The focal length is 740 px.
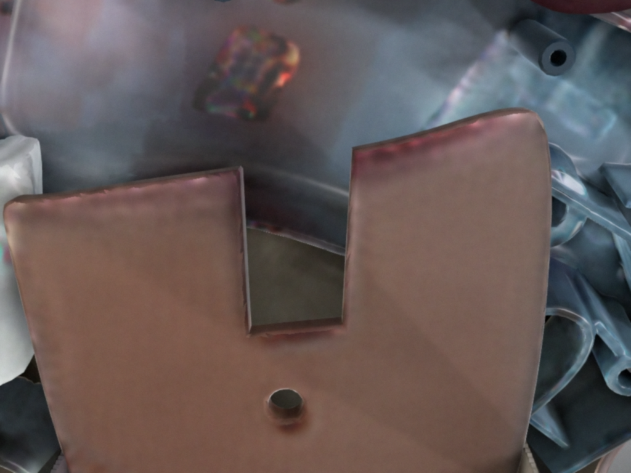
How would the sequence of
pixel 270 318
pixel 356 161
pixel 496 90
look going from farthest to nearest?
pixel 270 318 > pixel 496 90 > pixel 356 161

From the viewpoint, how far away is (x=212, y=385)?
0.354ft

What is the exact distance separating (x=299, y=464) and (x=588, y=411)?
87 millimetres

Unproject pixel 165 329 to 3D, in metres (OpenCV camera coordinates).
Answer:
(-0.021, 0.013, 0.104)

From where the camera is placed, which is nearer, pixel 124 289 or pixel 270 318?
pixel 124 289

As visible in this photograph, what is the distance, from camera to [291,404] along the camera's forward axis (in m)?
0.18

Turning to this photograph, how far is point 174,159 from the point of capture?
0.15m

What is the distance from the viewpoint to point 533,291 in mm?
103

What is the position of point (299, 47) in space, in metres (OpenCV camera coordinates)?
(-0.003, -0.037, 0.143)

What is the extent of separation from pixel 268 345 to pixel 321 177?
5.7cm

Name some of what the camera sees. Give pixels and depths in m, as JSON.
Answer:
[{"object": "pink brown slotted plate", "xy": [433, 327], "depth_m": 0.105}]

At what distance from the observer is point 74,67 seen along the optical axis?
0.14 m

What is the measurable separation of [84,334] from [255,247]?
6.5cm

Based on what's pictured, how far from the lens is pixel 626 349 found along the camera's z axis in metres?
0.15

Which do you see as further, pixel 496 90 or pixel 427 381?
pixel 496 90

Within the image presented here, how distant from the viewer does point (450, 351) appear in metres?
0.11

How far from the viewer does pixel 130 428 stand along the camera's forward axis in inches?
4.33

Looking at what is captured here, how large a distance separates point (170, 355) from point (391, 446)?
0.04 m
